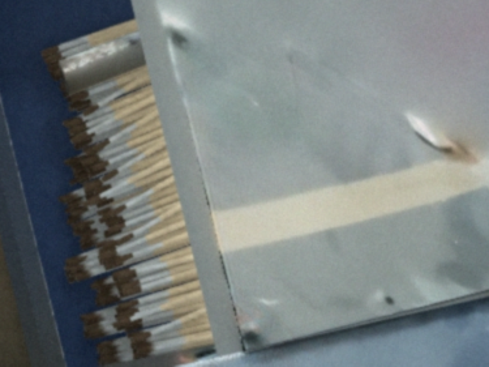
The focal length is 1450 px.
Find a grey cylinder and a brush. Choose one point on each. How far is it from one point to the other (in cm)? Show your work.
Grey cylinder: at (110, 62), depth ~ 124.8 cm
Brush: at (119, 116), depth ~ 126.5 cm
Offset in the image plane ~ 4.7 cm
Depth offset = 126.5 - 124.8 = 1.7 cm
Straight-line distance = sqrt(offset in the image plane**2 + depth offset**2) = sqrt(4.7**2 + 1.7**2) = 5.0 cm
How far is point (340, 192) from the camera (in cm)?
87.7
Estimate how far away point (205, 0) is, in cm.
88.2
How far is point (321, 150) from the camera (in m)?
0.879
